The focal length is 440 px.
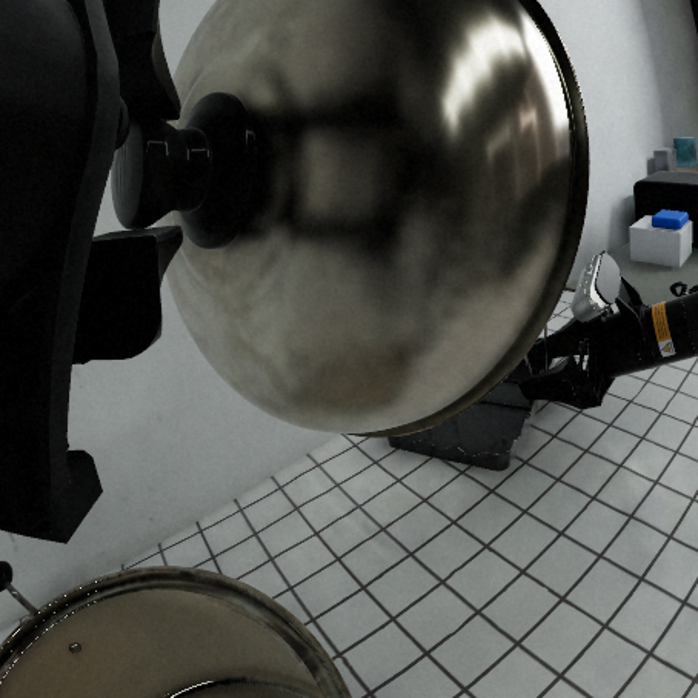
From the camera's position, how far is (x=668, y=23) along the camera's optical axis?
0.977m

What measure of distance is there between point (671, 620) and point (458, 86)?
1.081 ft

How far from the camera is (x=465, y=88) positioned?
8.4cm

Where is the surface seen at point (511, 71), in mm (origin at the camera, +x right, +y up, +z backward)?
(37, 64, -83)

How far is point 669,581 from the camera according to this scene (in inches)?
8.82

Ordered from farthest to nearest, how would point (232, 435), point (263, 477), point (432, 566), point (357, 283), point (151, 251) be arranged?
point (263, 477)
point (232, 435)
point (432, 566)
point (357, 283)
point (151, 251)

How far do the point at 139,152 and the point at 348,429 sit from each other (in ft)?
0.360

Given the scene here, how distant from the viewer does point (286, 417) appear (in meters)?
0.161

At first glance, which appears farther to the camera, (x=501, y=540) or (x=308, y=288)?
(x=501, y=540)

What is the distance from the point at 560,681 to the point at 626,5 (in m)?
1.396

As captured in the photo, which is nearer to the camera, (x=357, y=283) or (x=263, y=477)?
(x=357, y=283)

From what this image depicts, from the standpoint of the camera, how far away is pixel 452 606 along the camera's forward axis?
0.275m

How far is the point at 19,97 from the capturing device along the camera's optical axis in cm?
3.2

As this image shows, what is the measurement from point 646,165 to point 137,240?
1.284 m

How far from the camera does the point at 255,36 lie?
0.368 feet

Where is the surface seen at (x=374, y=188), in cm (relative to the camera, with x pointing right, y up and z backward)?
(0.6, 3.8, -9.9)

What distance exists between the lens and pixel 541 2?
544 millimetres
